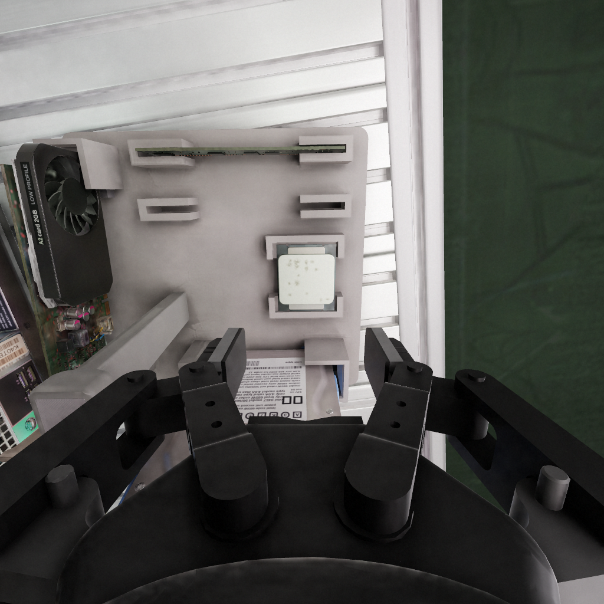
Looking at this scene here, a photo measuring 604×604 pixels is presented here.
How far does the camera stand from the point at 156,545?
0.183ft

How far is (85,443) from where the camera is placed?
0.259 feet

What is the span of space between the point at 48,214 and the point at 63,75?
0.399 ft

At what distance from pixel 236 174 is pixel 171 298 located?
10.5cm

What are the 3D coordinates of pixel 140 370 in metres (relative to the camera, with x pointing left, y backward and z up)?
(0.055, -0.111, -0.023)

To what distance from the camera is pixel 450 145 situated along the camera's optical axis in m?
0.997

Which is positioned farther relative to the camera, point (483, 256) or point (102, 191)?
point (483, 256)

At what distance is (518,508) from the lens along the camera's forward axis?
0.236ft

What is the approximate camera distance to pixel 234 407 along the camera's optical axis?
0.083 m

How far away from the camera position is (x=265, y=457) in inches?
2.94

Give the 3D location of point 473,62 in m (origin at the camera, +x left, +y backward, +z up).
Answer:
(-0.486, -0.929, 0.678)

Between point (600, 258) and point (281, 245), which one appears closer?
point (281, 245)

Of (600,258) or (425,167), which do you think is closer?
(425,167)

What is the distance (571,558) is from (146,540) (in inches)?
3.00

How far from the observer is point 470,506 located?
0.063m

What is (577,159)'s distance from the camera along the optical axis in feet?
3.307

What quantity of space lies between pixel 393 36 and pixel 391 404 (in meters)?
0.248
